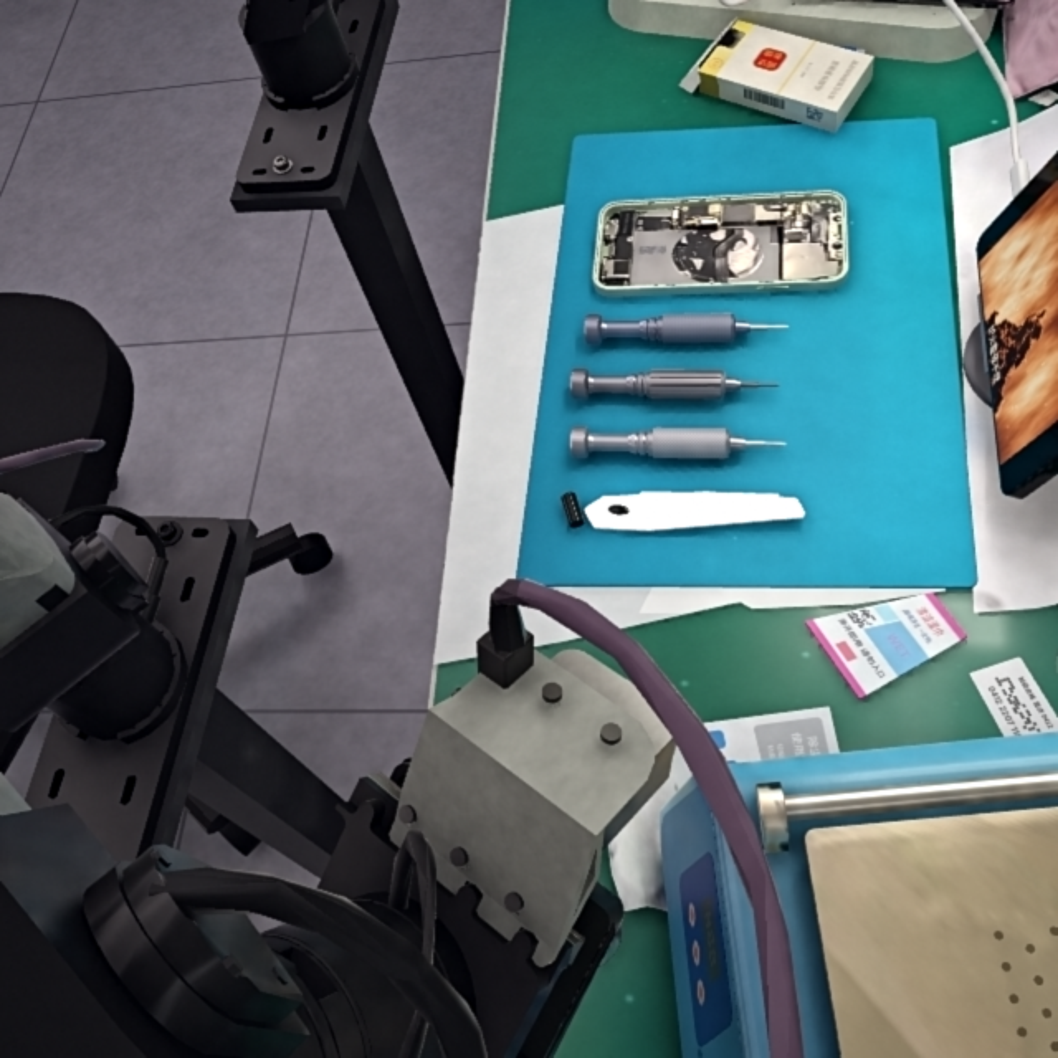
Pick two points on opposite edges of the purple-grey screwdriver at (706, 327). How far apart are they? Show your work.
Physical size ≈ 11.3 cm
Opposite edges: (585, 329), (788, 326)
Apparent size = √((788 - 585)² + (329 - 326)²) = 203 px
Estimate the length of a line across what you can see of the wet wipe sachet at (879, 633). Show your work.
Physical size ≈ 6.0 cm
Opposite edges: (832, 661), (938, 599)
Apparent size = √((938 - 832)² + (661 - 599)²) = 123 px
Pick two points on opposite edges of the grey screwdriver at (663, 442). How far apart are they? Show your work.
Physical size ≈ 11.1 cm
Opposite edges: (570, 442), (781, 442)
Apparent size = 781 - 570 = 211 px
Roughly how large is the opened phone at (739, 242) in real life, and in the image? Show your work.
Physical size ≈ 14.8 cm
Opposite edges: (595, 248), (847, 239)
Apparent size = √((847 - 595)² + (248 - 239)²) = 252 px
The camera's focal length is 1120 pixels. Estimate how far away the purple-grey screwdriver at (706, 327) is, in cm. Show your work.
Distance from the camera = focal length × physical size / apparent size = 1120 × 11.3 / 203 = 62.3 cm
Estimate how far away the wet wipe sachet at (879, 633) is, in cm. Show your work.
Distance from the camera = focal length × physical size / apparent size = 1120 × 6.0 / 123 = 54.6 cm
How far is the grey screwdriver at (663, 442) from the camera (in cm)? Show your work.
Distance from the camera = focal length × physical size / apparent size = 1120 × 11.1 / 211 = 58.9 cm
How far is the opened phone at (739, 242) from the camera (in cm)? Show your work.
Distance from the camera = focal length × physical size / apparent size = 1120 × 14.8 / 252 = 65.8 cm
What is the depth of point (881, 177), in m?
0.68
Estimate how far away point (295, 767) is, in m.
0.75
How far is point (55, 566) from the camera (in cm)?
44.0
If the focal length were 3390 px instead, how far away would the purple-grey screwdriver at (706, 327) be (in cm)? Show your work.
Distance from the camera = focal length × physical size / apparent size = 3390 × 11.3 / 203 = 188.7 cm
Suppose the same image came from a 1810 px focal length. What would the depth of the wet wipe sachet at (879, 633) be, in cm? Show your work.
Distance from the camera = focal length × physical size / apparent size = 1810 × 6.0 / 123 = 88.3 cm
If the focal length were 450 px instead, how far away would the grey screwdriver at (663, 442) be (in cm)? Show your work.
Distance from the camera = focal length × physical size / apparent size = 450 × 11.1 / 211 = 23.7 cm
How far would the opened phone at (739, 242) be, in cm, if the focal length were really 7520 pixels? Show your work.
Distance from the camera = focal length × physical size / apparent size = 7520 × 14.8 / 252 = 441.7 cm
